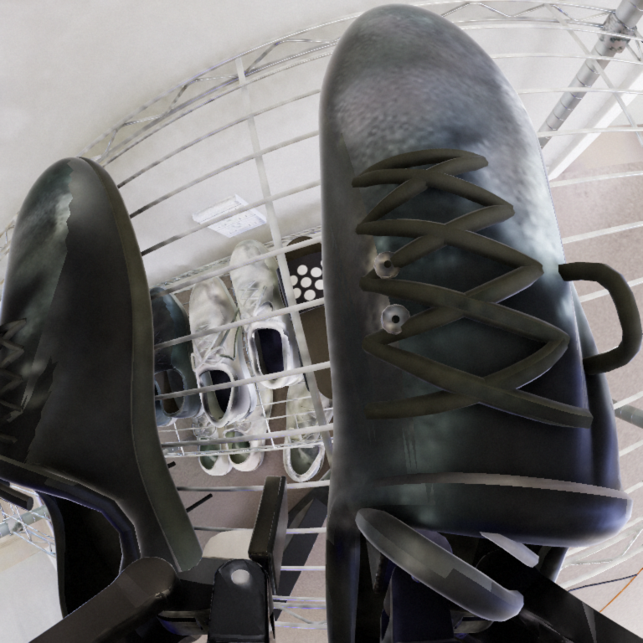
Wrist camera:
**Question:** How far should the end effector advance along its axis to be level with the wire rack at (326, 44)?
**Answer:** I'd say 12.6 cm.

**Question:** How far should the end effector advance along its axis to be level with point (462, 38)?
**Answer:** I'd say 1.7 cm.

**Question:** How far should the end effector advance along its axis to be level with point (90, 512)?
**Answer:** I'd say 3.8 cm.

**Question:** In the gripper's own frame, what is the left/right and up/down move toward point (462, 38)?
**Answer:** In the gripper's frame, pointing the fingers straight at point (462, 38) calls for a shift of 5.2 cm to the right and 16.7 cm up.

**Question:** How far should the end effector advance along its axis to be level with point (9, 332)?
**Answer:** I'd say 1.5 cm.

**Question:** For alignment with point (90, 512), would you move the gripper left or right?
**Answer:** My answer: left.

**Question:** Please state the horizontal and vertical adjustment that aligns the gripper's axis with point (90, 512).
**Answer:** The gripper should go 15.8 cm to the left and 8.1 cm down.

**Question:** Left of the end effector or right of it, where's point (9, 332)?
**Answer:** My answer: left.

